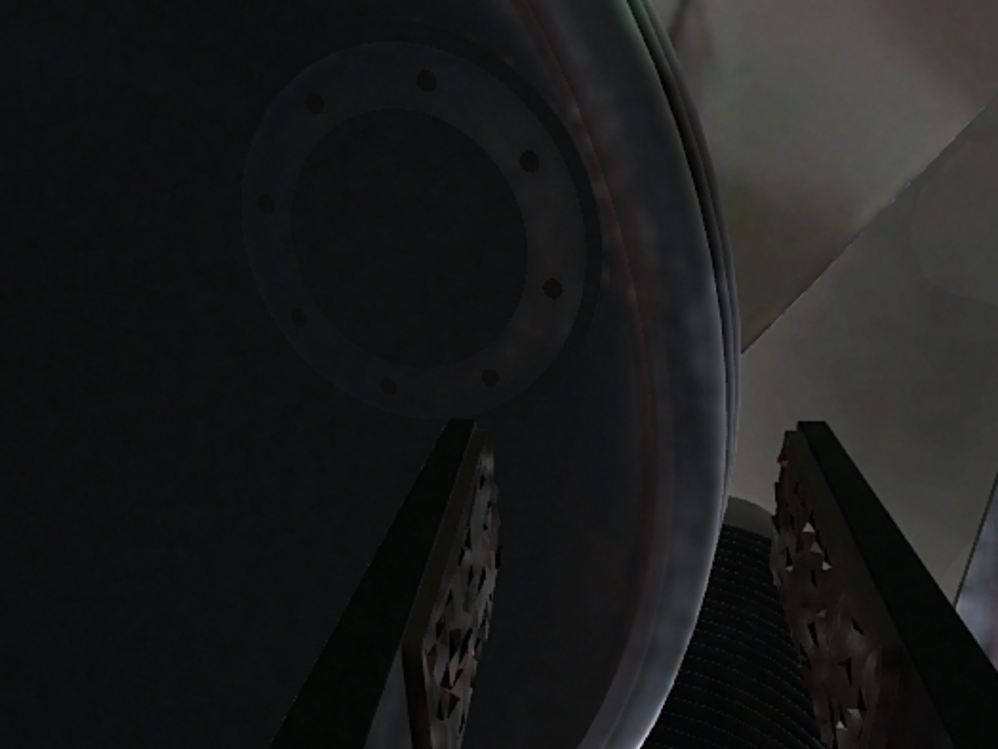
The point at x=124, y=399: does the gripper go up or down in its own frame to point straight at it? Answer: Go down.
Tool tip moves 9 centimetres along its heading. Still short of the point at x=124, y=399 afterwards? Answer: yes
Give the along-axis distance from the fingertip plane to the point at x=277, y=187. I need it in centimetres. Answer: 23.7 centimetres in the pointing direction.
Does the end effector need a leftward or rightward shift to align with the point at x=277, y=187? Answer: Left.
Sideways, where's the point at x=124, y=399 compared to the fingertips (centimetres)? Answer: Roughly 19.3 centimetres to the left.
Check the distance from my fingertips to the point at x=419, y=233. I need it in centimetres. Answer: 22.6 centimetres in a straight line.
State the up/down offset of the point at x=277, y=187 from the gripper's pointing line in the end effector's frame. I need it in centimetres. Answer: Jog 0.4 centimetres up.
